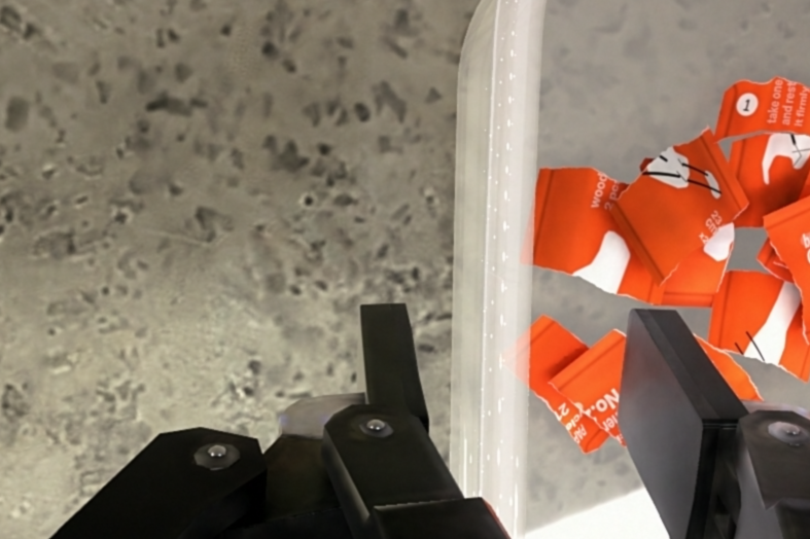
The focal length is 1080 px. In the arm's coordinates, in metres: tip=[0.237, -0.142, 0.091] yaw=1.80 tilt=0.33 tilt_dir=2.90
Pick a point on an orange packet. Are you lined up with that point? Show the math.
Orange packet: pixel (649, 218)
Going straight down, the gripper lands at: (472, 339)
Offset right in the picture ~ 0.036 m
Offset up in the picture ~ 0.021 m
Picture right, in the arm's axes = (cos(yaw), sin(yaw)) = (cos(1.80), sin(1.80)) = (-0.227, 0.974)
Picture up, in the arm's axes = (-sin(yaw), cos(yaw)) = (-0.974, -0.227)
Move = offset right * picture right + offset up * picture up = 0.036 * (-0.227, 0.974) + 0.021 * (-0.974, -0.227) = (-0.029, 0.030) m
New position = tip + move = (0.237, -0.142) + (-0.029, 0.030) = (0.208, -0.112) m
Length of the move = sqrt((-0.029)**2 + 0.030**2) = 0.042 m
Lined up (within 0.02 m)? 0.042 >= 0.02, so no
